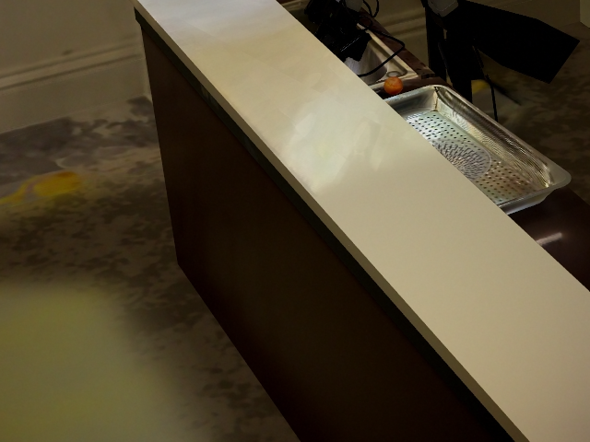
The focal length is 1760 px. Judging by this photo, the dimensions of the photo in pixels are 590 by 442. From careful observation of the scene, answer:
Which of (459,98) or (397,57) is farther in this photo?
(397,57)

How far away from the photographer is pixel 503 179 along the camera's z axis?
3804 mm

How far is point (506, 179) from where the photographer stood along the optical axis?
12.476 feet

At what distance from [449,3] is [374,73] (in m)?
0.32

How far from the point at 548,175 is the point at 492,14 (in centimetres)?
208.3

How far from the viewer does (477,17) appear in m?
5.74

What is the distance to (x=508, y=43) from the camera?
554.7 cm

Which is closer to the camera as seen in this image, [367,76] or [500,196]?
[500,196]

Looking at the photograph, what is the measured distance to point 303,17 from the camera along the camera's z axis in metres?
4.72

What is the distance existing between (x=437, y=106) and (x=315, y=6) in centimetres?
51.4

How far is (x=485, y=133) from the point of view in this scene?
12.961ft

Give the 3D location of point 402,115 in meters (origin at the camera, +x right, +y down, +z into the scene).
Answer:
(0.250, -0.246, 4.106)

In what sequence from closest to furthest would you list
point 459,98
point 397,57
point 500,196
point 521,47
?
point 500,196, point 459,98, point 397,57, point 521,47

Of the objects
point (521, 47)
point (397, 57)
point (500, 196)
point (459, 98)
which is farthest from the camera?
point (521, 47)

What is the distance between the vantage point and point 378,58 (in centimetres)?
442.4

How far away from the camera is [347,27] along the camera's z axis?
410.7 centimetres

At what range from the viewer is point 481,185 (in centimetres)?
378.9

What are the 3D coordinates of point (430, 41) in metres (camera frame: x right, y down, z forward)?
(0.370, -0.487, 4.795)

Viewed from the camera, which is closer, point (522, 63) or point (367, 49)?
point (367, 49)

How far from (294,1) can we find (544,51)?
4.374 ft

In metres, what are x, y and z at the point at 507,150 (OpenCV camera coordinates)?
(0.467, -0.155, 3.875)

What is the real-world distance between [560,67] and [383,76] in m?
1.73

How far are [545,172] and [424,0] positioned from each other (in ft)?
3.39
